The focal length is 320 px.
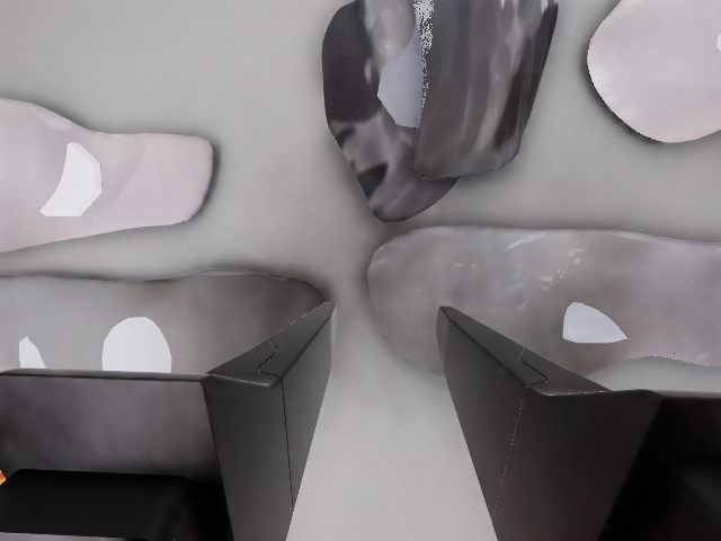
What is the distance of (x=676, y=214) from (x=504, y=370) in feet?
0.39

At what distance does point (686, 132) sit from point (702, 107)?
10mm

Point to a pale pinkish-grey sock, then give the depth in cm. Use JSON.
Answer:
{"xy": [127, 175], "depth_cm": 11.9}

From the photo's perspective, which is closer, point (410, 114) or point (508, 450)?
point (508, 450)

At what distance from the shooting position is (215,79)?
0.12 meters

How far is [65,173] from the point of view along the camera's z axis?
11.9 centimetres

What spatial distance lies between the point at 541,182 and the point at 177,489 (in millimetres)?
139

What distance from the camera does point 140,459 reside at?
0.04m

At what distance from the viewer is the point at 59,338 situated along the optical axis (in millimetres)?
124

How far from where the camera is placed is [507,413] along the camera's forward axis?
6.3 centimetres

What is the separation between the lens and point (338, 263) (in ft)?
0.41

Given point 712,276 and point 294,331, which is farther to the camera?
point 712,276

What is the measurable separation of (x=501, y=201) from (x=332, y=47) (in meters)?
0.08

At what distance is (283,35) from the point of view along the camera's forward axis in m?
0.12

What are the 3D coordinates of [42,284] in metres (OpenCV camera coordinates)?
(-0.122, 0.005, 0.121)

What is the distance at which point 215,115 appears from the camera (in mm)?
122

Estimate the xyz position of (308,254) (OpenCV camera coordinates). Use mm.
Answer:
(-21, -6, 126)

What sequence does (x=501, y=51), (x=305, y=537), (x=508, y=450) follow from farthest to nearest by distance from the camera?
(x=305, y=537)
(x=501, y=51)
(x=508, y=450)
